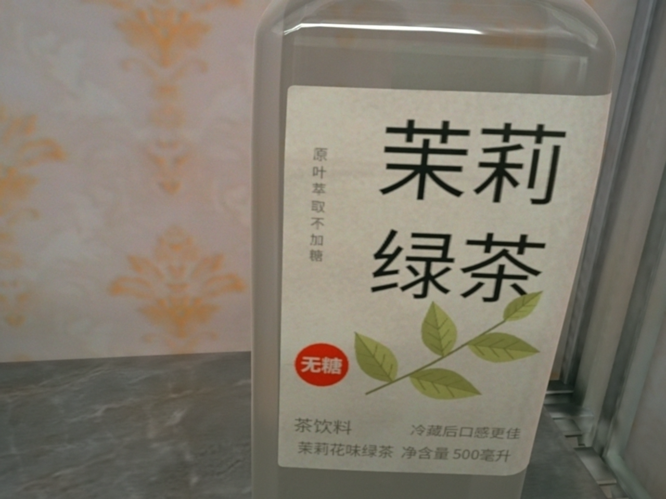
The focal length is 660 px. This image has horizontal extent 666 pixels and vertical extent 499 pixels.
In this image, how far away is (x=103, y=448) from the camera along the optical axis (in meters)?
0.249

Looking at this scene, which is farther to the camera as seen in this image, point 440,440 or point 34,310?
point 34,310

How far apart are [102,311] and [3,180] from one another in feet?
0.228

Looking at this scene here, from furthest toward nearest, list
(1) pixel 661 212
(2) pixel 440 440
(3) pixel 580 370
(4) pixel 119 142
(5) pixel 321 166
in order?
(3) pixel 580 370 > (1) pixel 661 212 > (4) pixel 119 142 > (2) pixel 440 440 > (5) pixel 321 166

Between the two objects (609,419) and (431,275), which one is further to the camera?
(609,419)

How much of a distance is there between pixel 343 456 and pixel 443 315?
38mm

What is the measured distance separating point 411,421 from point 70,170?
0.646ft

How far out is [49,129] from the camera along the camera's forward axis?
262mm

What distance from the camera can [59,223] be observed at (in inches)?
10.90

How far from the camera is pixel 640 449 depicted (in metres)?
0.325

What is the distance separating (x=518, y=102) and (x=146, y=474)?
0.195m

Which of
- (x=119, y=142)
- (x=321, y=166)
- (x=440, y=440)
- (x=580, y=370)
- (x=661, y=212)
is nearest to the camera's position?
(x=321, y=166)

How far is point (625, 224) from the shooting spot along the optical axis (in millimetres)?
280

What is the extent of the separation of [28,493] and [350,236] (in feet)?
0.586

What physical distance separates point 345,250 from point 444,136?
26mm

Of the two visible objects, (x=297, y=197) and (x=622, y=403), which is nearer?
(x=297, y=197)

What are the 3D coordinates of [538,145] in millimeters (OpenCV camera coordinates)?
(33, -17, 106)

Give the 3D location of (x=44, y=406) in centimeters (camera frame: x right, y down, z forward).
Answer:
(-11.8, 6.5, 26.9)

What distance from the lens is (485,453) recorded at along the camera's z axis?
134 millimetres

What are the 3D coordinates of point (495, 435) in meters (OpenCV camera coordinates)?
(0.033, 0.037, 0.132)

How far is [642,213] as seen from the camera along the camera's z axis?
0.277m

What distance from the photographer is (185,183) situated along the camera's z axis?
277 millimetres

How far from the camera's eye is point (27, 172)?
0.267 meters
